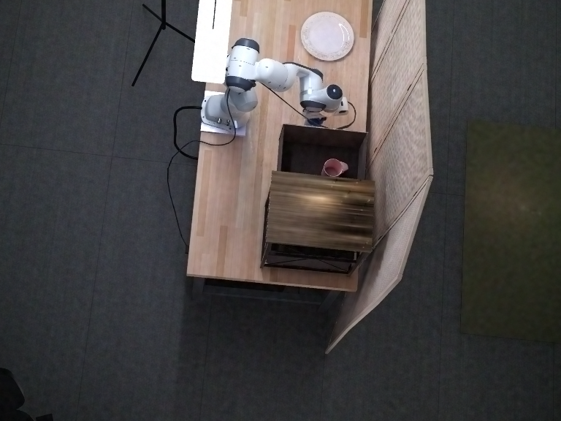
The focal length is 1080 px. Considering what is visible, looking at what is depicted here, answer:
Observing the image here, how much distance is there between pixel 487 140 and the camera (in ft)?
19.383

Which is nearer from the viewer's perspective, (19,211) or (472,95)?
(19,211)

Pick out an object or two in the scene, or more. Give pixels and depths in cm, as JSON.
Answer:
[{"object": "pink cup", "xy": [336, 167], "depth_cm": 464.1}, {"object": "brown drawer cabinet", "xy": [296, 210], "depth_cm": 437.3}, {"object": "white plate", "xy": [329, 28], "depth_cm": 514.3}]

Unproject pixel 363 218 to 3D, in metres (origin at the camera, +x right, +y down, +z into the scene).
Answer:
(0.338, 0.034, 4.391)

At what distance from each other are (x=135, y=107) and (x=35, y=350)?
1385mm

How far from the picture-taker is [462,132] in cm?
591.5

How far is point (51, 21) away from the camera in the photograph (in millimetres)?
5854

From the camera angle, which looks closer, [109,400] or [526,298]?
[109,400]

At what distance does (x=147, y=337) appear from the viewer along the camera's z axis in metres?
5.417

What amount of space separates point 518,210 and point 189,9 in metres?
2.109

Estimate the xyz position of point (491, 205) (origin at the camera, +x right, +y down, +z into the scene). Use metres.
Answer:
(1.141, -0.026, 5.801)

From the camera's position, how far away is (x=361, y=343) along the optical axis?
18.109 feet

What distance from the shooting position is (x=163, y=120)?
5757 millimetres

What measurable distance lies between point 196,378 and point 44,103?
65.65 inches

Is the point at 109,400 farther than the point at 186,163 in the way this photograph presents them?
No

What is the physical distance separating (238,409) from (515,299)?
156.8cm

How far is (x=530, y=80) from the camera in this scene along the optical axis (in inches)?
238.20

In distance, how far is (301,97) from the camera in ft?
14.875
